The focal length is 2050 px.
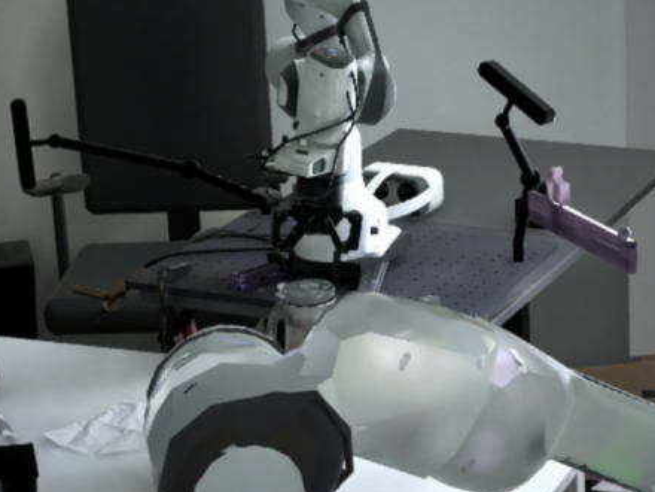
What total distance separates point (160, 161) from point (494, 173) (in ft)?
2.51

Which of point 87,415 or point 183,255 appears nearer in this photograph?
point 87,415

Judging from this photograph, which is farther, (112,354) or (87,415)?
(112,354)

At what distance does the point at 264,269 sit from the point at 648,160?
1.11 meters

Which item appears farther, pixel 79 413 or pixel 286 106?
pixel 79 413

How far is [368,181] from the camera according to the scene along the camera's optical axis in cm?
415.4

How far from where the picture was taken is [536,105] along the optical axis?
3545 mm

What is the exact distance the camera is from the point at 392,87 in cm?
319.2

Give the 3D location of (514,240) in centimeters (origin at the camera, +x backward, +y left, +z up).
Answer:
(-378.2, -34.4, 1.0)

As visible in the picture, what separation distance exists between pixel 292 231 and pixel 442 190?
1013mm

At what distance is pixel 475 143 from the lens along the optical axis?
4.62 meters

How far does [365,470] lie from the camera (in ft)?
10.24

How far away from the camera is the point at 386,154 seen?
4564 millimetres

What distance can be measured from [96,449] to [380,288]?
66.6cm

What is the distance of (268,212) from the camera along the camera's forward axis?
13.497ft

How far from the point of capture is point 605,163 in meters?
4.43

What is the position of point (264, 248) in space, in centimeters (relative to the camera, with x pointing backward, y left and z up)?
(-389.4, 12.0, -0.4)
